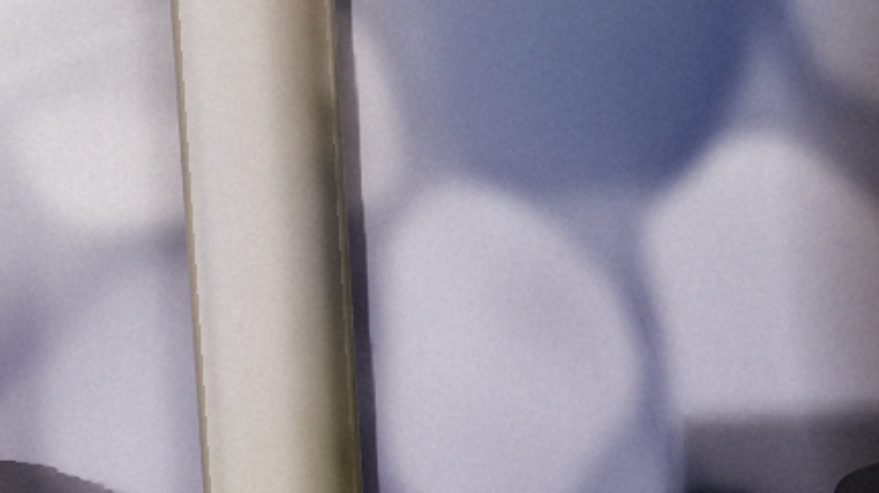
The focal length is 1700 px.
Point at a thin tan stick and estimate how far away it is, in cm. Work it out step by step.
Position in the image: (275, 447)
Opposite edges: (193, 329), (353, 320)
Span in the image = √((353 - 193)² + (329 - 320)²) = 160 px
True span ≈ 1.9 cm
Depth = focal length × true span / span in the image = 1700 × 1.9 / 160 = 20.2 cm
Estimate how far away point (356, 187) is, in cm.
21.3
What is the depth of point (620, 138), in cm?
21.2
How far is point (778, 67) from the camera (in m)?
0.212
